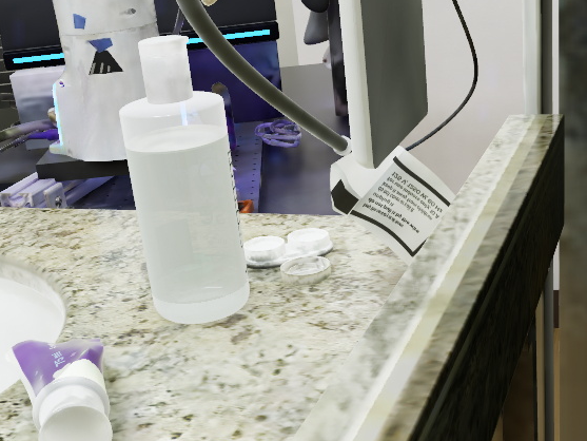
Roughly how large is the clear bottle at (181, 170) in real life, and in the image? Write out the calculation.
Real span ~ 16.1 cm
Edge pixels: (159, 36), (207, 322)
Span in the image = sqrt((207 - 159)**2 + (322 - 36)**2) = 290 px
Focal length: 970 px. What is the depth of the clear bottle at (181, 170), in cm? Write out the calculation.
Depth = focal length * real span / span in the image = 970 * 16.1 / 290 = 53.9 cm
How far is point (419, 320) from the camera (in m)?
0.370
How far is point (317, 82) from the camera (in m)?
1.781
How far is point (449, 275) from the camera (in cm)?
40.6
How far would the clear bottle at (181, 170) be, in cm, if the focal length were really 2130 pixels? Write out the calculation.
Depth = focal length * real span / span in the image = 2130 * 16.1 / 290 = 118.3 cm
